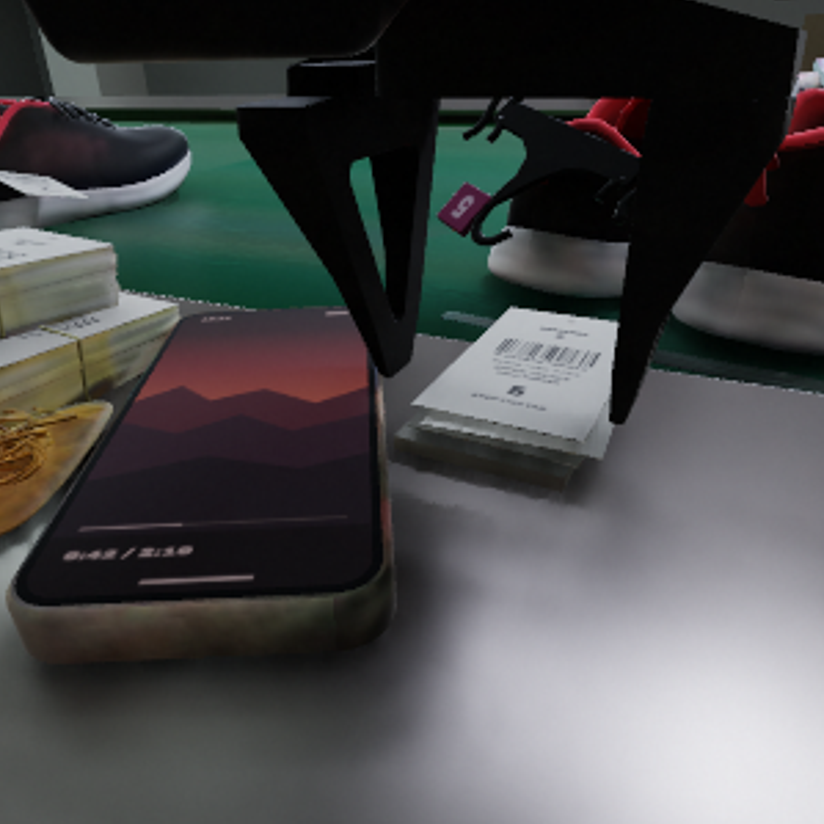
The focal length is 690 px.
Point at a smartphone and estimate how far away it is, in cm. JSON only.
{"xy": [287, 508], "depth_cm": 14.2}
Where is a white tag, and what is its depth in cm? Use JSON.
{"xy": [500, 378], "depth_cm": 19.6}
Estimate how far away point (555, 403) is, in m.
0.182
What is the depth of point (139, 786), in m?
0.106
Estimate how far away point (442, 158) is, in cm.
74.3
